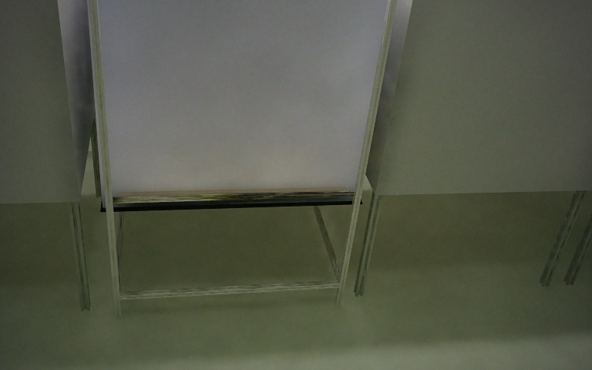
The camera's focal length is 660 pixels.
Q: How far are point (203, 188) and point (494, 156) from each other? Measure in feet.
A: Estimated: 4.7 ft.
Q: I'd like to know which is nearer the camera: point (293, 129) or point (372, 229).
A: It looks like point (293, 129) is nearer.
Q: Find the depth of point (573, 129). Measure in feet.
A: Roughly 10.6 ft.
Q: I'm wondering how far point (372, 229) is from point (451, 184). Measure in feet.
A: That's roughly 1.5 ft.
Q: Find the distance between point (494, 156) and the camera. Measure in feet.
A: 10.6 ft.
Q: Is point (451, 184) in excess of 23 ft from the lens? (yes/no)
A: no
Q: Please report the distance between the lens and point (159, 169). Measure in feet.
A: Maybe 9.6 ft.
Q: Does the gap between the lens and point (203, 188) exceed 4 ft? (yes/no)
A: yes
